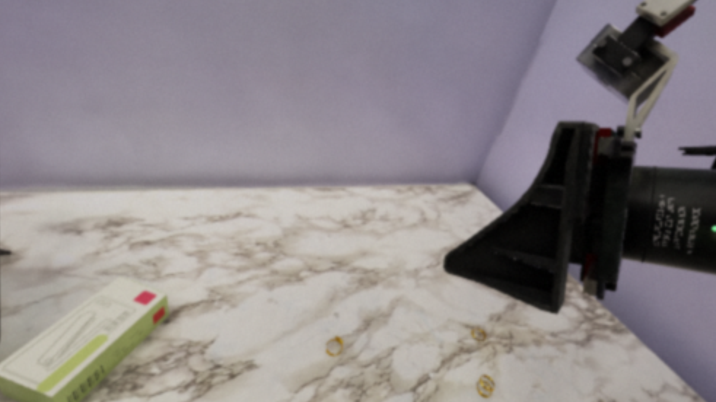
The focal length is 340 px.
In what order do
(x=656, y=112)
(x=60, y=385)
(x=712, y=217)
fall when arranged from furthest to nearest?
(x=656, y=112)
(x=60, y=385)
(x=712, y=217)

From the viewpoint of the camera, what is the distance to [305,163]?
2.130ft

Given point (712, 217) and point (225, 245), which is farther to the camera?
point (225, 245)

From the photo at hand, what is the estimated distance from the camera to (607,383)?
0.421 m

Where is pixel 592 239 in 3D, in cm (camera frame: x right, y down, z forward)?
(15.2, 2.5, 20.5)

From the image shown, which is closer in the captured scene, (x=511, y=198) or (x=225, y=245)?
(x=225, y=245)

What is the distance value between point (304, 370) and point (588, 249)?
301mm

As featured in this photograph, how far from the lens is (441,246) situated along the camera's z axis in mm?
596

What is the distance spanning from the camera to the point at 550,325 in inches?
19.25

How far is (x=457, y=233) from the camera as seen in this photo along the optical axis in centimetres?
64.0

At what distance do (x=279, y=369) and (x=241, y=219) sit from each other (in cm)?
25.4

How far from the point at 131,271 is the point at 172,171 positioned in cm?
18.9

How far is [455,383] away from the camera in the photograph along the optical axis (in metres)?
0.387

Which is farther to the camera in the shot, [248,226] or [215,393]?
[248,226]

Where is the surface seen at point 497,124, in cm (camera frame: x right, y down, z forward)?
(33.1, -17.9, 76.7)

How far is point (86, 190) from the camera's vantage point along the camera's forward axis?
550mm

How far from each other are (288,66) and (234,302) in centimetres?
34.4

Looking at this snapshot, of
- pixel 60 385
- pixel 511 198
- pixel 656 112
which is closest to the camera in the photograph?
pixel 60 385

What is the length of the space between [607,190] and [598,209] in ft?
0.072

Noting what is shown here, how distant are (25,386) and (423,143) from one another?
63.6 cm

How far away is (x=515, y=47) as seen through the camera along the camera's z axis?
66.0 cm

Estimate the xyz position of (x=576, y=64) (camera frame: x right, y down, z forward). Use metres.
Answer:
(0.416, -0.258, 0.603)

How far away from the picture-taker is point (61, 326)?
0.335 m
